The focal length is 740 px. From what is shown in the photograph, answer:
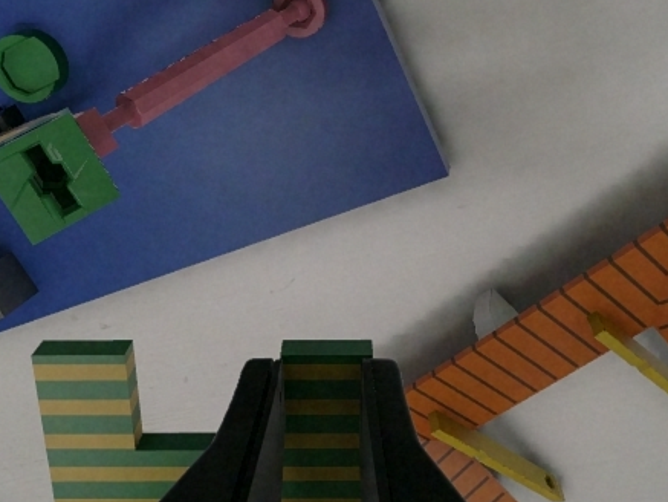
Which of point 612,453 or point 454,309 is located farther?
point 612,453

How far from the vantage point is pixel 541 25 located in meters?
0.30

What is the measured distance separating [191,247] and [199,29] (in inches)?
4.30

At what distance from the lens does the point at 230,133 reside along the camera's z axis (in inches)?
13.22

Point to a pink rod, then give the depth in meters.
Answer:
(220, 63), 0.261 meters

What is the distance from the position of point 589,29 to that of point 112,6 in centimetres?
20.2

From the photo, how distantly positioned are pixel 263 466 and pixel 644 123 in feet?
0.83

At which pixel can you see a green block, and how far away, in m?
(35, 189), 0.181 m

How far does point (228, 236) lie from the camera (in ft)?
1.19

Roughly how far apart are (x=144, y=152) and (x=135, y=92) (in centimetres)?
11.2

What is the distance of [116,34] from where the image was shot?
0.32 metres

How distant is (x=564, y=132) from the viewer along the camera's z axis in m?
0.32

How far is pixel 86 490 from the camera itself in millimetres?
158

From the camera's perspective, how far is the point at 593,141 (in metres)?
0.32

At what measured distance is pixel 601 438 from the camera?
39.4 centimetres

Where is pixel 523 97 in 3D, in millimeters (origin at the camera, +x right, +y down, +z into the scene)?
(82, -66, 314)

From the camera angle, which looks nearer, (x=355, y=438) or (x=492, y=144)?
(x=355, y=438)

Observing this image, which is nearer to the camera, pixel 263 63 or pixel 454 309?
pixel 263 63

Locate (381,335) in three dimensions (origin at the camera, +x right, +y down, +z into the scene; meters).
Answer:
(0.025, 0.044, 0.390)
